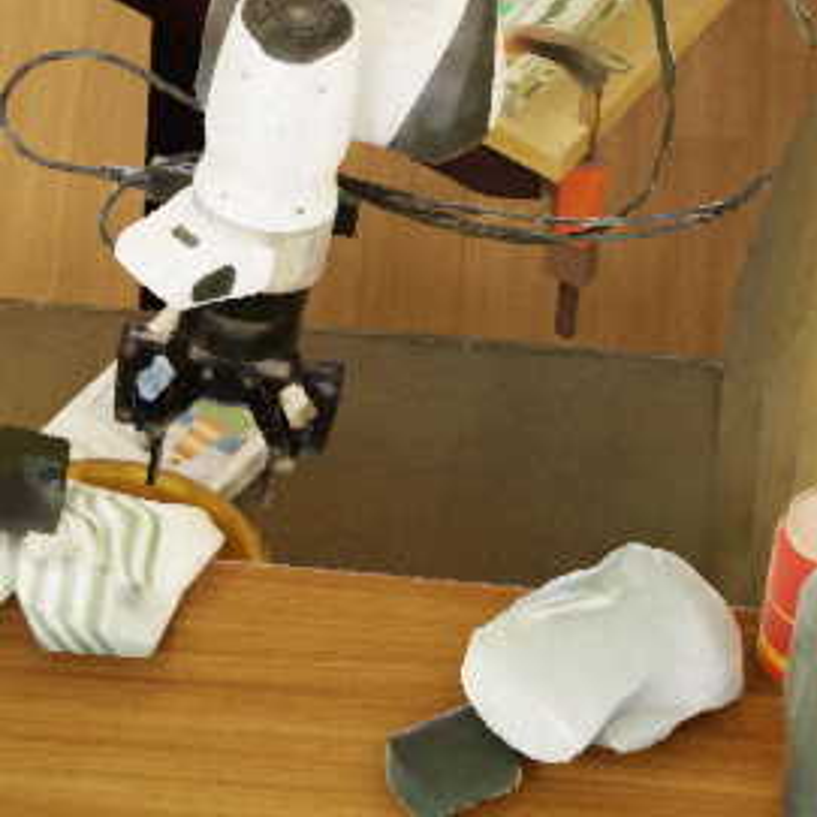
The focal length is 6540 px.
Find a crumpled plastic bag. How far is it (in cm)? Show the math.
Location: (541, 655)
Opposite edges: (485, 721), (723, 602)
Size in pixels = √((723 − 485)² + (721 − 602)²) = 266 px
True size ≈ 15.3 cm
Depth = focal length × true size ÷ size in pixels = 6540 × 15.3 ÷ 266 = 376.2 cm
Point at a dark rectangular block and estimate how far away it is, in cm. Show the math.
Location: (447, 743)
Opposite edges: (392, 785), (503, 741)
Size in pixels = √((503 − 392)² + (785 − 741)²) = 119 px
True size ≈ 6.7 cm
Depth = focal length × true size ÷ size in pixels = 6540 × 6.7 ÷ 119 = 368.2 cm
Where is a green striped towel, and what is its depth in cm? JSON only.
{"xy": [61, 595], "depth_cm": 370.4}
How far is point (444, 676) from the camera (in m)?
3.766
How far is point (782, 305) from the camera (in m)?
4.572
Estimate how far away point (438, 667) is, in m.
3.770
